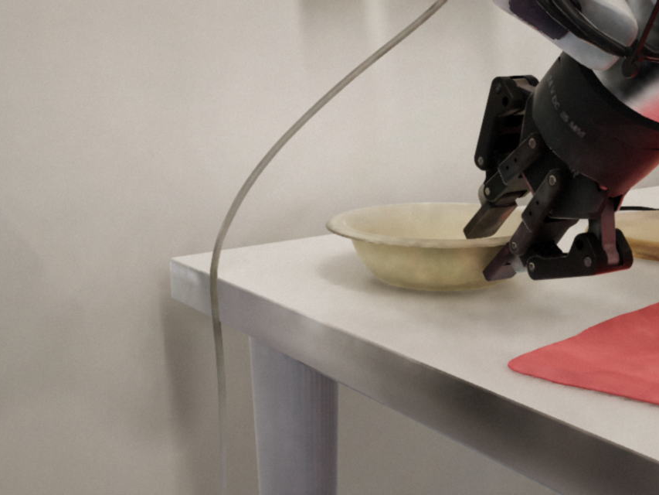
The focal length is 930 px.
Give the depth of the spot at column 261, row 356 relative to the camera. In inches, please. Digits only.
27.6

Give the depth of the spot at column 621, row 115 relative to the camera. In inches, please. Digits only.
17.1

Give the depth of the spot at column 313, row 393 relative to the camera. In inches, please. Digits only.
27.6

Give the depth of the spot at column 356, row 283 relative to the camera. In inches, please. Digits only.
24.7

